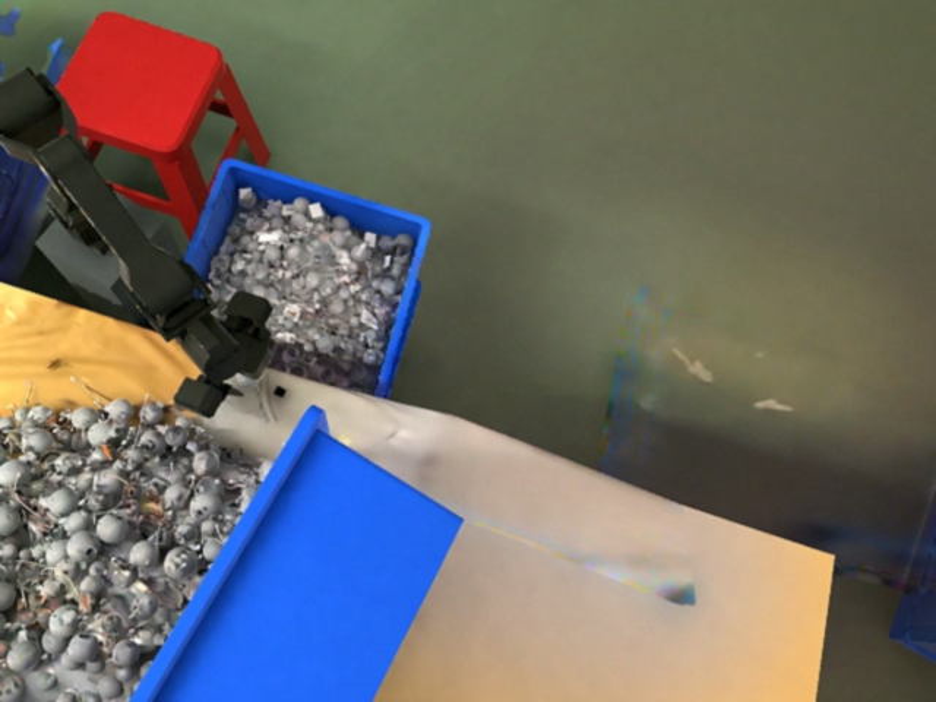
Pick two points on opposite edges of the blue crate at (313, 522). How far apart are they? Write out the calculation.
True size ≈ 19.7 cm
Opposite edges: (219, 551), (394, 658)
Size in pixels = sqrt((394 - 219)^2 + (658 - 551)^2) = 205 px
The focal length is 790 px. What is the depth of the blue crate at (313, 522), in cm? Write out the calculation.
Depth = focal length * true size / size in pixels = 790 * 19.7 / 205 = 75.9 cm
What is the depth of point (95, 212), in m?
0.90
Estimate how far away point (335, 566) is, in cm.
77.9
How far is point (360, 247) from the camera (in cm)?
151.0
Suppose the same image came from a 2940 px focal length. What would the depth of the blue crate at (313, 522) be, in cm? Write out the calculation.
Depth = focal length * true size / size in pixels = 2940 * 19.7 / 205 = 282.5 cm
